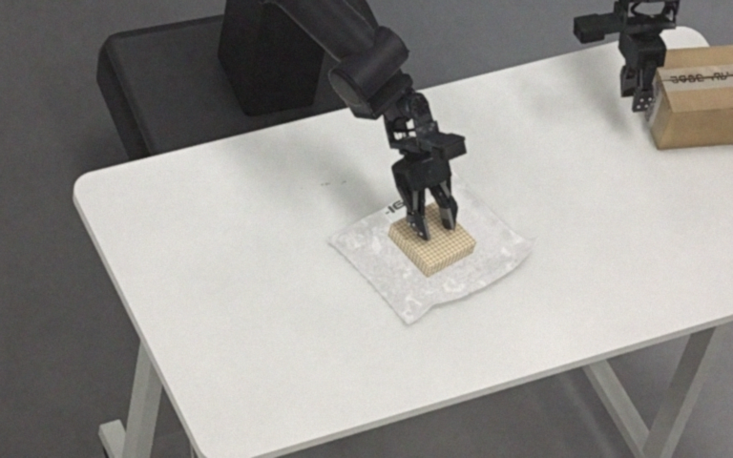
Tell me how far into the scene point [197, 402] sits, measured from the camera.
4.22 m
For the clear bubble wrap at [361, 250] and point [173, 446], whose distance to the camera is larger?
point [173, 446]
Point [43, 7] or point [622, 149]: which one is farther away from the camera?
point [43, 7]
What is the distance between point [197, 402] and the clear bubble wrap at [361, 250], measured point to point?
0.41 m
